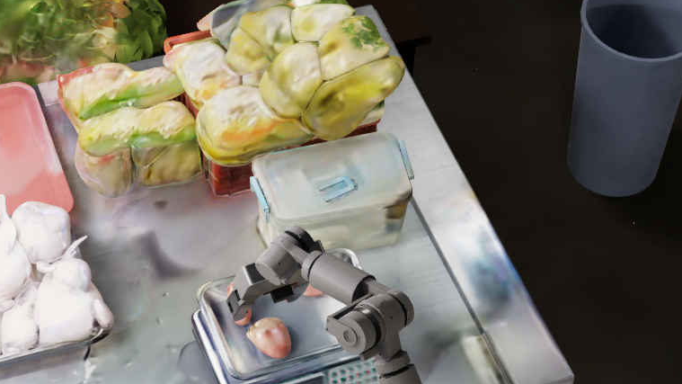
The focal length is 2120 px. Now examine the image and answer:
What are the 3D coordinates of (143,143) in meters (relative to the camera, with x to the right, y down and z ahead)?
(-0.451, -0.111, 4.823)

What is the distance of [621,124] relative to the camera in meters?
5.879

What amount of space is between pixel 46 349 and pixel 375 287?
96.2cm

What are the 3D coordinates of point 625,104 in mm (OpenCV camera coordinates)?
(780, -239, 5812)

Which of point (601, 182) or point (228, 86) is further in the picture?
point (601, 182)

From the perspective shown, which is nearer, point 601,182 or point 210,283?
point 210,283

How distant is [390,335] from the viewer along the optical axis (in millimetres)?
3856

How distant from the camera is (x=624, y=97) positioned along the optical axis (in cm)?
579.0

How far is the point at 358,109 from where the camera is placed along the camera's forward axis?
188.49 inches

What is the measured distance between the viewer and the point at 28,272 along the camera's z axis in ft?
15.135

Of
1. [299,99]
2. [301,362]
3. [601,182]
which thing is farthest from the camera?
[601,182]

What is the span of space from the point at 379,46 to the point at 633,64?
3.524ft

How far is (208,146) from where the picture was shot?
479.9 centimetres

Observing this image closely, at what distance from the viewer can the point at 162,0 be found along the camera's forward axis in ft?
18.370

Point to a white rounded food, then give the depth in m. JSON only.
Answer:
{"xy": [51, 229], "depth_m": 4.660}

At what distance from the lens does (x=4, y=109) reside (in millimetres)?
5103

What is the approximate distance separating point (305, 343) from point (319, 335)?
0.120 feet

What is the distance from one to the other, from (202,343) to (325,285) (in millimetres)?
662
